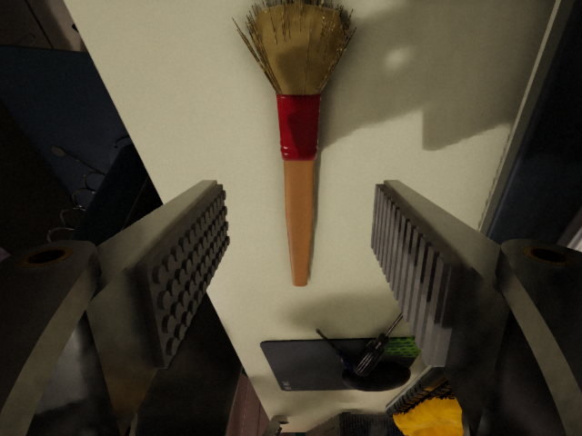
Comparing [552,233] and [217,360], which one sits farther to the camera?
[217,360]

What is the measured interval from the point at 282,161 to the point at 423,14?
0.09 meters

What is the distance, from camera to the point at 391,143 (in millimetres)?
160

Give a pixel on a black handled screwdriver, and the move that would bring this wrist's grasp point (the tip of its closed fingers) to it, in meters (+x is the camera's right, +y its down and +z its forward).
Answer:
[375,351], offset (0.089, 0.147, 0.243)

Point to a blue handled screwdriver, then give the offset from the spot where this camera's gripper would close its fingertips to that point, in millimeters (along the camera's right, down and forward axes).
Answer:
(347,360), offset (67, 175, 286)

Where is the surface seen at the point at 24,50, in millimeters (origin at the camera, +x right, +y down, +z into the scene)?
(-485, -306, 614)

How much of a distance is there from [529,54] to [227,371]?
1.883 feet

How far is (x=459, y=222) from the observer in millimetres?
66

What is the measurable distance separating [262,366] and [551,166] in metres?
0.43

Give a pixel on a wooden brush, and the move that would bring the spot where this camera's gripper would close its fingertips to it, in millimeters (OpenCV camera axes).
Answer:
[296,34], offset (-1, -63, 6)

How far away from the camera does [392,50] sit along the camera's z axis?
126mm

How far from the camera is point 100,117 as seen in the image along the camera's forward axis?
719 mm

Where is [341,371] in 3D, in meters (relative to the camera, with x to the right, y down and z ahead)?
(0.074, 0.221, 0.465)

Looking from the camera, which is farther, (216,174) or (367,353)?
(367,353)

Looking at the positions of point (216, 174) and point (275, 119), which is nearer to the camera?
point (275, 119)

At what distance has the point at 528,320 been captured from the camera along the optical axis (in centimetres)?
3.3

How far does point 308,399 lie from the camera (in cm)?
62.7

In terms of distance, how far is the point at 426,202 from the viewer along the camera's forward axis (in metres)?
0.08

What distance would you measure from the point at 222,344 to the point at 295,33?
0.51m

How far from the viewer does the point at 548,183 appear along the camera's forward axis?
0.13 metres
